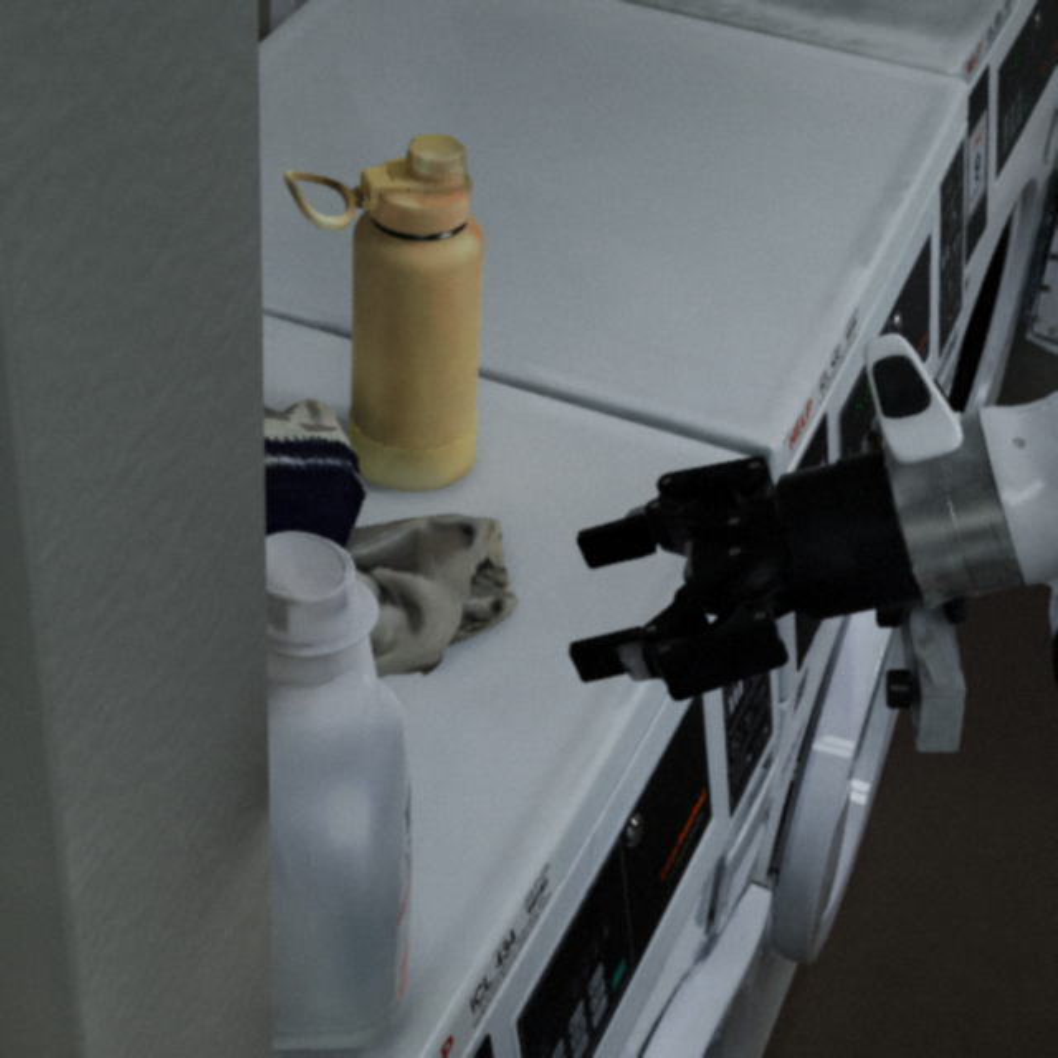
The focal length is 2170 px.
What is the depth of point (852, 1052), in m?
2.621
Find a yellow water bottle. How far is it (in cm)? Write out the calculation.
Pixel: (402, 384)
Edge pixels: (352, 350), (479, 354)
Size in the image = √((479 - 352)² + (354 - 350)²) = 127 px
Real size ≈ 9.0 cm
Distance = focal length · real size / size in the image = 2170 · 9.0 / 127 = 153.8 cm
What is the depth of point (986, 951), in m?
2.758
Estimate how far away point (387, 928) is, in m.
1.125
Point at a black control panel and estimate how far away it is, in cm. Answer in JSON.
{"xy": [645, 891], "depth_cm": 150.4}
